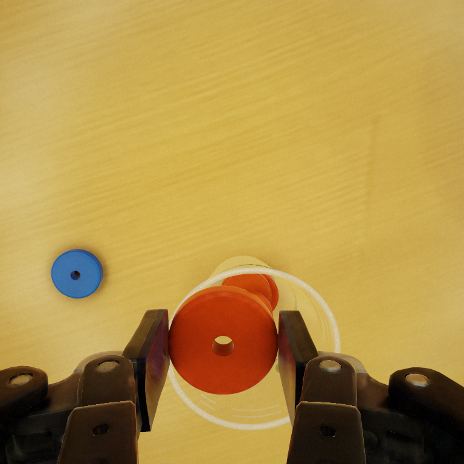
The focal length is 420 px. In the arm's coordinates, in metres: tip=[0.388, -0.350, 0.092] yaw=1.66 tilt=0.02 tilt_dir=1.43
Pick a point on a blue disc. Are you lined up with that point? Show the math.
Blue disc: pixel (87, 270)
Going straight down, the gripper lands at: (223, 275)
Gap right in the picture ~ -0.104 m
Gap up in the picture ~ -0.027 m
Picture right, in the arm's axes = (cos(yaw), sin(yaw)) = (cos(1.66), sin(1.66)) = (-0.089, 0.996)
Picture up, in the arm's axes = (-sin(yaw), cos(yaw)) = (-0.996, -0.089)
Move = gap right * picture right + gap up * picture up = -0.104 * (-0.089, 0.996) + (-0.027) * (-0.996, -0.089) = (0.036, -0.101) m
New position = tip + move = (0.388, -0.350) + (0.036, -0.101) = (0.424, -0.451) m
Distance to move = sqrt(0.036**2 + (-0.101)**2) = 0.107 m
Lined up (within 0.02 m)? 0.107 >= 0.02, so no
